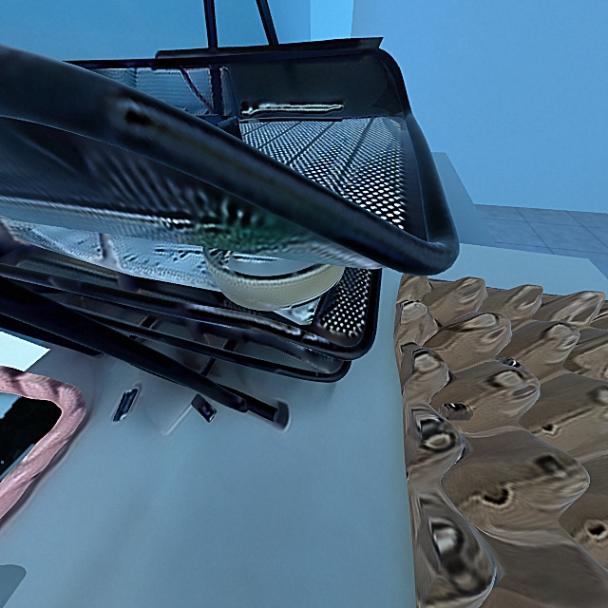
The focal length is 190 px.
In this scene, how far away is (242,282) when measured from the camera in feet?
0.30

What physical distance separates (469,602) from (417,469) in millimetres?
48

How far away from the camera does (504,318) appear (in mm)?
165

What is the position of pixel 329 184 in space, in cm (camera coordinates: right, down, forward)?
(1.1, -5.3, 8.4)

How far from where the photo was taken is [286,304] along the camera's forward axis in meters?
0.10

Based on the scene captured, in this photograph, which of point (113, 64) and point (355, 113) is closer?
point (355, 113)

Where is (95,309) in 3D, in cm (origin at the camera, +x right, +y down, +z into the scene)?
(-23.8, 0.6, 21.6)

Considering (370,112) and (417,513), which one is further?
(370,112)

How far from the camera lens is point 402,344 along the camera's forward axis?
0.601ft

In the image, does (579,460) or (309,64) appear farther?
(309,64)

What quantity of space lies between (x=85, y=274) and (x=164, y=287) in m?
0.07

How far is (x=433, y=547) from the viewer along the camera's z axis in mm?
98

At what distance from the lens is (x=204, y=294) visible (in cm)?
12.7

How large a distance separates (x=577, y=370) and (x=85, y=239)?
44.7 cm

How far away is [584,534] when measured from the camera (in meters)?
0.12

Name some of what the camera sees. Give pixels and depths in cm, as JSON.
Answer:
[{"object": "beige tape roll", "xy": [288, 295], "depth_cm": 9.5}, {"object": "black mesh document tray", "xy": [354, 212], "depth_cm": 2.8}]

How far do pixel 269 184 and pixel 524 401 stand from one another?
213mm

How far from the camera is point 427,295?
22.0 centimetres
